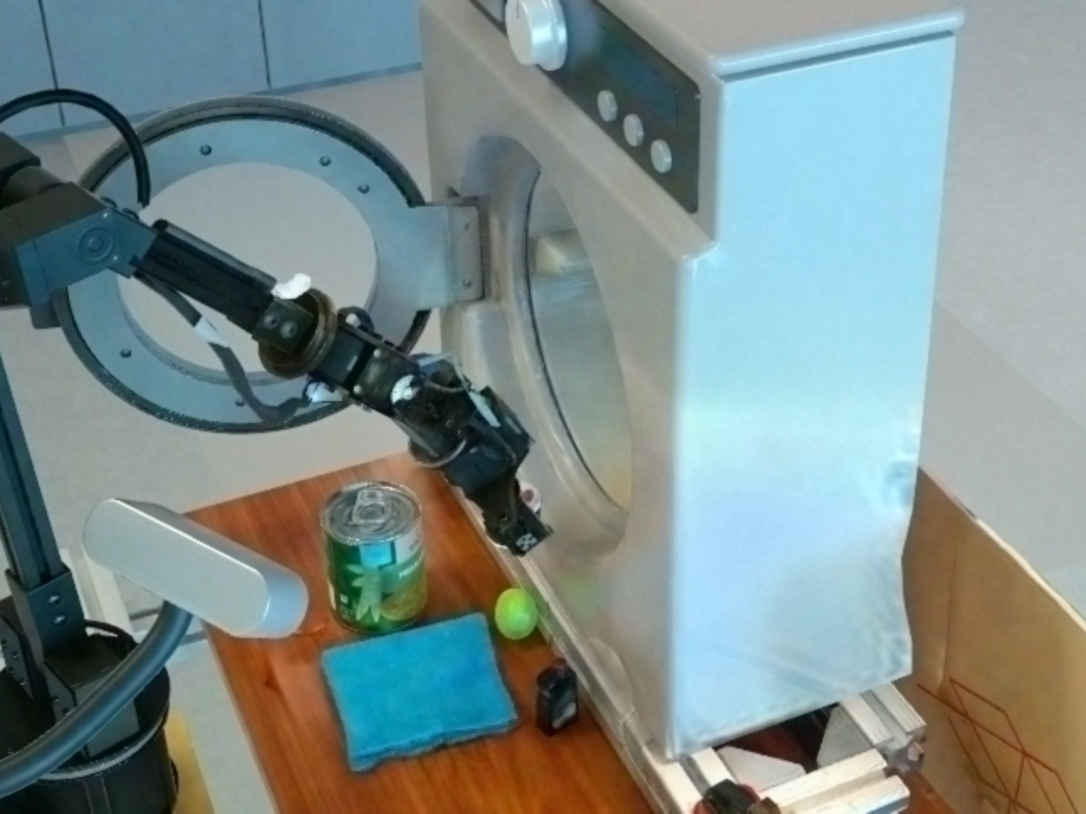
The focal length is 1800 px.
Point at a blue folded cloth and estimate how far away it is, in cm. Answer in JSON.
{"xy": [454, 702], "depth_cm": 114.5}
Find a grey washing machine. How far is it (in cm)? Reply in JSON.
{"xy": [771, 166], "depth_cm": 85.9}
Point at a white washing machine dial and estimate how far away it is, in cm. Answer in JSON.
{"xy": [544, 24], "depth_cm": 97.2}
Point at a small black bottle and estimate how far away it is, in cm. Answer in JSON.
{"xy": [559, 710], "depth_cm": 112.2}
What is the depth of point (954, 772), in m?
1.153
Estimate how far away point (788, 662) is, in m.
1.054
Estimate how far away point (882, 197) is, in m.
0.901
